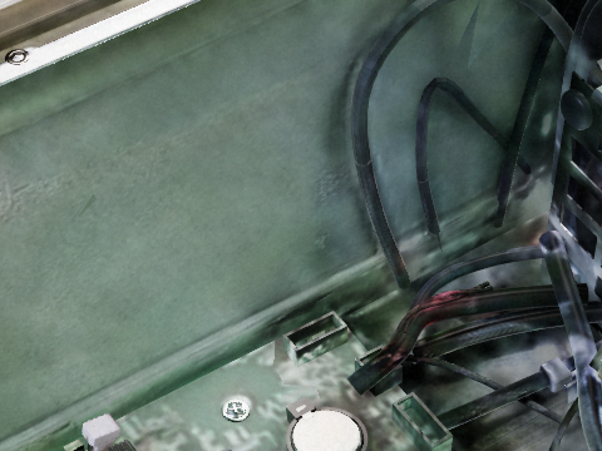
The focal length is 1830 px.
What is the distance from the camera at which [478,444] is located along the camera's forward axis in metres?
0.52

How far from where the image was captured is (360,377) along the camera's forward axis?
0.51 m

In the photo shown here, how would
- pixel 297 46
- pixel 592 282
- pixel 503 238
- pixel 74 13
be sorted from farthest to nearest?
pixel 503 238 → pixel 592 282 → pixel 297 46 → pixel 74 13

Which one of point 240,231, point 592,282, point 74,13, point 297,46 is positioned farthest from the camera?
point 592,282

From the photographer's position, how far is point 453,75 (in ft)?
1.64

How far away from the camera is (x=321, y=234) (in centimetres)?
51.7

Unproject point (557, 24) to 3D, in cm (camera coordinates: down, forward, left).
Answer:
(-5.5, 50.1, -7.0)

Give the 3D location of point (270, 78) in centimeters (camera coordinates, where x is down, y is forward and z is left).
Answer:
(-3.7, 45.8, 0.8)

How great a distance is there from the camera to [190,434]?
0.51 meters

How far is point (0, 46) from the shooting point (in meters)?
0.40

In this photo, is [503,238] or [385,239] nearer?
[385,239]

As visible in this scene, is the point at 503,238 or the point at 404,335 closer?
the point at 404,335

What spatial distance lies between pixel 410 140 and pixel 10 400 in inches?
5.14

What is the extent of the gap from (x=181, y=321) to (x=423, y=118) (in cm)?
8.7

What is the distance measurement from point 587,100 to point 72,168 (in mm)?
144

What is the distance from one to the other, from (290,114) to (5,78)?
10.2cm

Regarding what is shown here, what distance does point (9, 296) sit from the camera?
45.4 cm

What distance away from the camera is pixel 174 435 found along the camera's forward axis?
20.04 inches

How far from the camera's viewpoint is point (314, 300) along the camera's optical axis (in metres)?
0.53

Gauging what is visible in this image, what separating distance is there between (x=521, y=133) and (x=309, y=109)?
0.09 meters

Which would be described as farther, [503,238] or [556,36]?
[503,238]

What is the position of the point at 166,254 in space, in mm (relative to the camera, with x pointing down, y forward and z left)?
(8, 484, 36)
